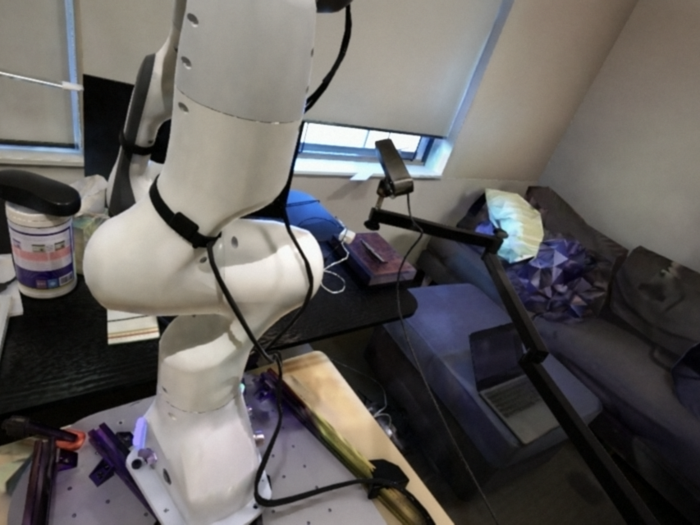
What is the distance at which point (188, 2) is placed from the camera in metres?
0.302

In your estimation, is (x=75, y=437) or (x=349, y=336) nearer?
(x=75, y=437)

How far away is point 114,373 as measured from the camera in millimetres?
779

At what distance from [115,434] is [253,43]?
24.12 inches

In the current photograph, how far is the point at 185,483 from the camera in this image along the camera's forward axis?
0.516 meters

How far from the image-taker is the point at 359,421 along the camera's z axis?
0.821 meters

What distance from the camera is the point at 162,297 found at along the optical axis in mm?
403

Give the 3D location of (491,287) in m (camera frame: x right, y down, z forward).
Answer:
(0.753, 0.133, 2.200)

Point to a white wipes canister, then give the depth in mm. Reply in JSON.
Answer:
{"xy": [39, 230], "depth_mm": 790}

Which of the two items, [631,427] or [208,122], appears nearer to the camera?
[208,122]

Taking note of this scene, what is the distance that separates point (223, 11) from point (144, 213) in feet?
0.636

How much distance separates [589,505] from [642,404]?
0.475 meters

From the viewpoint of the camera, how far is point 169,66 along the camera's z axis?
1.533ft

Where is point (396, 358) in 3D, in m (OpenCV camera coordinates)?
(0.202, 0.419, 1.791)

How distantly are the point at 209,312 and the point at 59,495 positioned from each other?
0.384 metres

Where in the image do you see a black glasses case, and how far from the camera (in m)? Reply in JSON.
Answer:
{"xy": [33, 189], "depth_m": 0.763}

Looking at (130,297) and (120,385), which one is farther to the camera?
(120,385)

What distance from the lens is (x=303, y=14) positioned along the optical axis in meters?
0.303

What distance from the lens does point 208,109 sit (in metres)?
0.317
